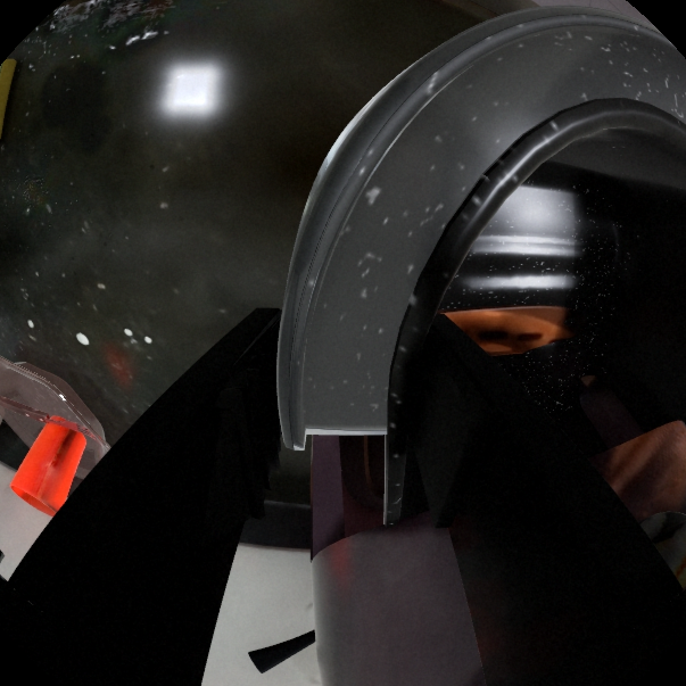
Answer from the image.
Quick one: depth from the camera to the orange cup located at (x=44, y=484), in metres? 0.195 m
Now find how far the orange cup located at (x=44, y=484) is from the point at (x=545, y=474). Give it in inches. 16.2 in
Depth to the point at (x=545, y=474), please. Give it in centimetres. 2.5 cm
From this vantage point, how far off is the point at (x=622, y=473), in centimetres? 7.5 cm
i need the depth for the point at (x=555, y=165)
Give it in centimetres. 12.1 cm
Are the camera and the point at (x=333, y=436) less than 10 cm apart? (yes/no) No
